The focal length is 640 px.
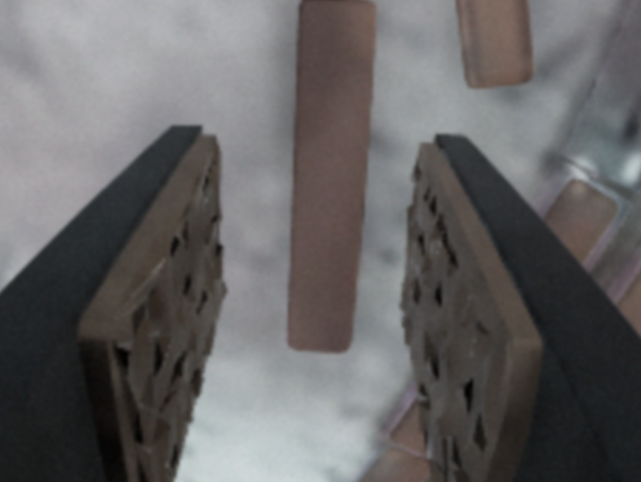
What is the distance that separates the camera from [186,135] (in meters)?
0.074

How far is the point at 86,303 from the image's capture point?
0.040 meters

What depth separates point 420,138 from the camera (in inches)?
4.19

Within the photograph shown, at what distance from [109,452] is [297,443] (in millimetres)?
96

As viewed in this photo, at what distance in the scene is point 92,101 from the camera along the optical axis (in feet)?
0.342

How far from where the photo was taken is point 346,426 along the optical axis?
0.130 meters

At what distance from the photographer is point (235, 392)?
0.127 metres

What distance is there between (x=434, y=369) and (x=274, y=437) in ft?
0.265

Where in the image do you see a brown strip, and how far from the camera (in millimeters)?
(317, 232), 111 millimeters

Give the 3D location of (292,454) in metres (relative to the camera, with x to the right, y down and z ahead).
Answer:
(-0.006, 0.046, 0.134)

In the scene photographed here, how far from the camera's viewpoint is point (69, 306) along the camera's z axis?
1.51 inches

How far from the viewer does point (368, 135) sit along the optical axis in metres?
0.105

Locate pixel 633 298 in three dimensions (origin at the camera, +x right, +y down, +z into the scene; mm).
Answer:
(62, 11, 116)
